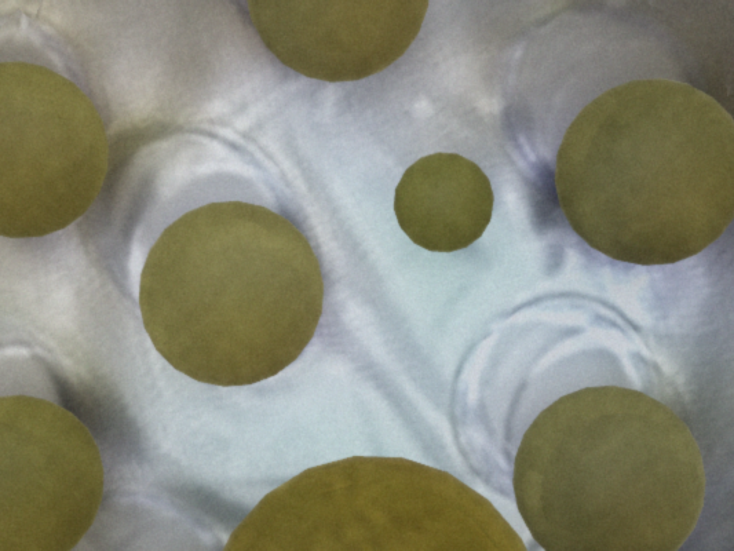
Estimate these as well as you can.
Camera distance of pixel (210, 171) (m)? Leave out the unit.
0.202
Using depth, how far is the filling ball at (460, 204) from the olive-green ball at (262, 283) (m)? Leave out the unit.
0.040
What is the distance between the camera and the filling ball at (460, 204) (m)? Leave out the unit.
0.180
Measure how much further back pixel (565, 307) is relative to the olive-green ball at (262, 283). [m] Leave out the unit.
0.028
